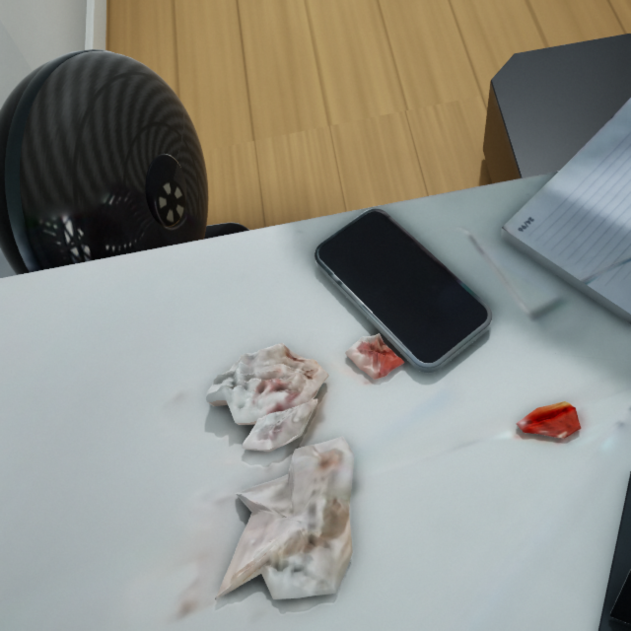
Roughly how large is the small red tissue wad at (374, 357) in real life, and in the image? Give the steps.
True size ≈ 3.6 cm
Edges: (358, 339), (389, 373)
Size in the image = sqrt((389 - 358)^2 + (373 - 339)^2) = 46 px
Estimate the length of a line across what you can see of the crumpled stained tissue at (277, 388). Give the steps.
True size ≈ 7.7 cm
Edges: (238, 423), (313, 358)
Size in the image = sqrt((313 - 238)^2 + (423 - 358)^2) = 99 px
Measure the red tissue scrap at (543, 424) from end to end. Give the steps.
True size ≈ 4.2 cm
Edges: (521, 430), (577, 416)
Size in the image = sqrt((577 - 521)^2 + (430 - 416)^2) = 58 px
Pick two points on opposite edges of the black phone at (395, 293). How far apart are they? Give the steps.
True size ≈ 7.9 cm
Edges: (369, 320), (434, 257)
Size in the image = sqrt((434 - 369)^2 + (320 - 257)^2) = 91 px
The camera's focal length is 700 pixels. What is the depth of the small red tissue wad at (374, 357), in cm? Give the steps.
Depth = focal length * true size / size in the image = 700 * 3.6 / 46 = 54.8 cm
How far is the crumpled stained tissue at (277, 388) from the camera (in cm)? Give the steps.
Depth = focal length * true size / size in the image = 700 * 7.7 / 99 = 54.4 cm
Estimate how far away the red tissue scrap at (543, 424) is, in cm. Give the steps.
Depth = focal length * true size / size in the image = 700 * 4.2 / 58 = 50.7 cm
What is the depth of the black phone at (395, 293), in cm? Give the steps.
Depth = focal length * true size / size in the image = 700 * 7.9 / 91 = 60.8 cm
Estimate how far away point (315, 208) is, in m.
1.61
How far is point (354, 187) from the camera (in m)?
1.62
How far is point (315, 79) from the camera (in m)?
1.80
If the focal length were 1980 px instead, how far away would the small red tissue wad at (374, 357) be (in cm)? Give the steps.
Depth = focal length * true size / size in the image = 1980 * 3.6 / 46 = 155.0 cm
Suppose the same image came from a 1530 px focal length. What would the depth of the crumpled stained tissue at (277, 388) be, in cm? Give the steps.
Depth = focal length * true size / size in the image = 1530 * 7.7 / 99 = 119.0 cm
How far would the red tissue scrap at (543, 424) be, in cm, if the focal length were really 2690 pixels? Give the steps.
Depth = focal length * true size / size in the image = 2690 * 4.2 / 58 = 194.8 cm
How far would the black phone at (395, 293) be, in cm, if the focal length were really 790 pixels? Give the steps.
Depth = focal length * true size / size in the image = 790 * 7.9 / 91 = 68.6 cm
